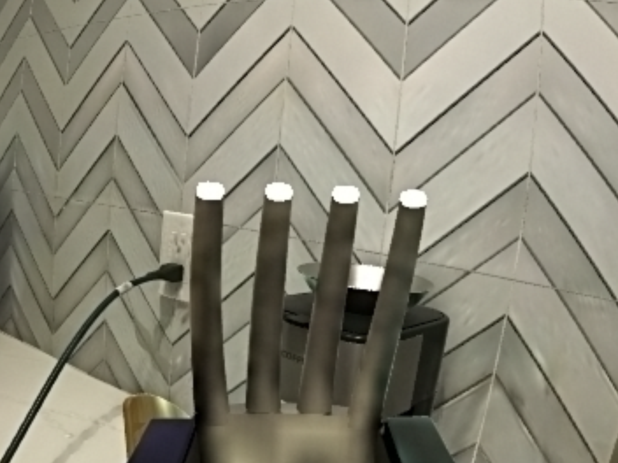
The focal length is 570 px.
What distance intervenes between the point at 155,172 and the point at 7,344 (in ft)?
1.645

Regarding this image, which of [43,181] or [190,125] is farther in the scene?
[43,181]

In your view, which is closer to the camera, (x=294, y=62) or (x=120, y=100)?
(x=294, y=62)

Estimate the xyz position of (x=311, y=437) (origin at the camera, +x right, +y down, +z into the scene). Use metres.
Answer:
(0.001, 0.029, 0.077)

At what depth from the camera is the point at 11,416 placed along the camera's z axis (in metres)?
0.702

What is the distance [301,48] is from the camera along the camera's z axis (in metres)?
0.671

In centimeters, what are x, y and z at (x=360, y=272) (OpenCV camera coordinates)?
(5.5, 4.4, 60.3)

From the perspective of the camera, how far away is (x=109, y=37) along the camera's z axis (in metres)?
0.837

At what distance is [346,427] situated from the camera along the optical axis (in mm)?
76

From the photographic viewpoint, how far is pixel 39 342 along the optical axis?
0.967 meters

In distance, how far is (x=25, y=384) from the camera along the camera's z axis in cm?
81.5

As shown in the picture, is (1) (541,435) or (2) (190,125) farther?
(2) (190,125)

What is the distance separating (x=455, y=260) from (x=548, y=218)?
0.109m

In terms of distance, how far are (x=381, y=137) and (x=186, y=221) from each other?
0.966ft

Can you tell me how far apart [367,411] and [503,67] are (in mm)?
557

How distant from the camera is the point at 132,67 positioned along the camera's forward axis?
2.670 feet

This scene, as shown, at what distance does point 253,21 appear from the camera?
2.301ft
